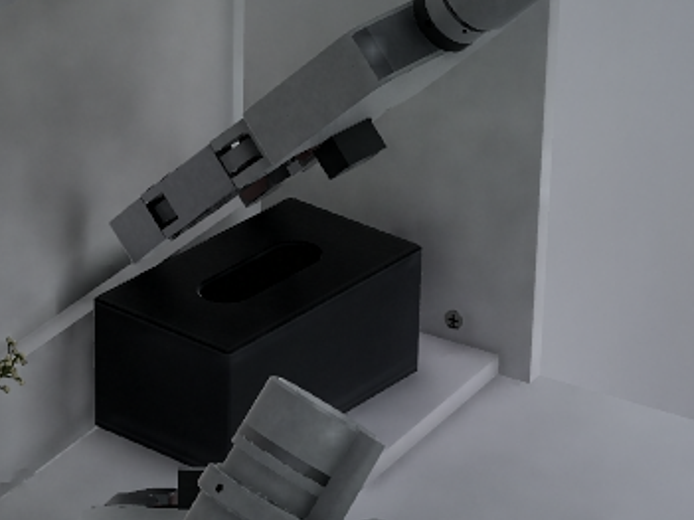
* **depth reading for the surface at <260, 386>:** 2.40 m
* **the surface at <352, 40> depth (from camera):** 2.27 m
* **depth to the surface at <291, 226>:** 2.53 m
* **the surface at <198, 226> camera range:** 2.57 m
* **range the surface at <554, 8> to the surface at <260, 386>:** 0.32 m
* **measured depth of the surface at <422, 105>:** 2.53 m
* **line length the surface at <198, 226> to the surface at <352, 40>:** 0.35 m
* **depth at the surface at <554, 8>:** 2.45 m
